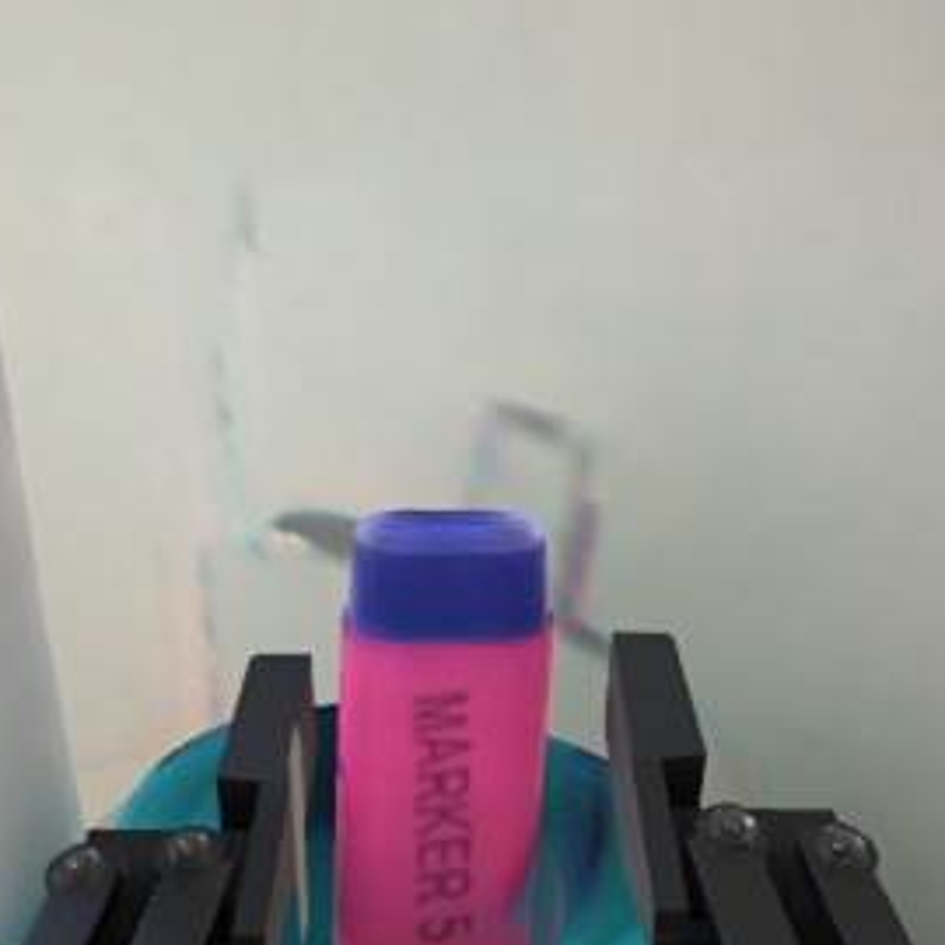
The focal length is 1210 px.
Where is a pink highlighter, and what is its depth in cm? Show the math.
Pixel: (477, 782)
Edges: (339, 743), (545, 748)
Size in pixels = √((545 − 339)² + (748 − 743)²) = 206 px
True size ≈ 2.5 cm
Distance = focal length × true size / size in pixels = 1210 × 2.5 / 206 = 14.7 cm
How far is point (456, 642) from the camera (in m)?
0.141
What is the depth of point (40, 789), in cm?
12.9
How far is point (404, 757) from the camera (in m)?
0.145
